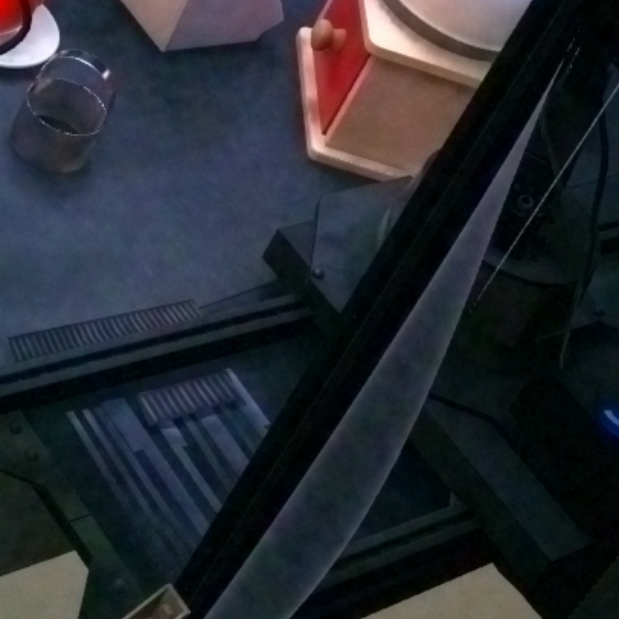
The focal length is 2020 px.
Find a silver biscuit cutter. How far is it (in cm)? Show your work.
Position in the image: (69, 102)
Opposite edges: (37, 166), (92, 54)
Size in pixels = √((92 − 37)² + (166 − 54)²) = 125 px
Real size ≈ 8.1 cm
Distance = focal length × real size ÷ size in pixels = 2020 × 8.1 ÷ 125 = 130.9 cm
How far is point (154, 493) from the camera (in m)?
1.12
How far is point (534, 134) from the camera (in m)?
1.18
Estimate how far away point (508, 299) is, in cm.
121.3
